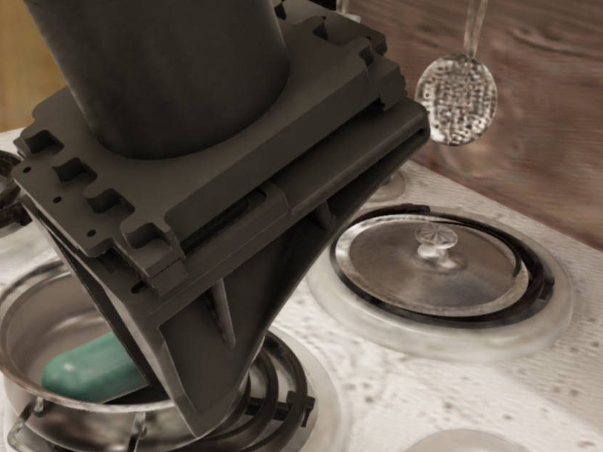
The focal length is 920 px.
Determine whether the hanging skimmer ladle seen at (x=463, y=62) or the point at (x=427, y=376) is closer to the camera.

The point at (x=427, y=376).

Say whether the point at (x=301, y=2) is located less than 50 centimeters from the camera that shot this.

Yes.

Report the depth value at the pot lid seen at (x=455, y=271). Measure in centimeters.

43.8 centimeters.

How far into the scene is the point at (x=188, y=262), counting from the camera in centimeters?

22.8 centimeters.

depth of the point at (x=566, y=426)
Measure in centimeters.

38.2 centimeters.

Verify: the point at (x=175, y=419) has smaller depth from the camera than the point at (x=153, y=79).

No.

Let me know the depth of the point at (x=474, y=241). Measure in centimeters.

47.1 centimeters.

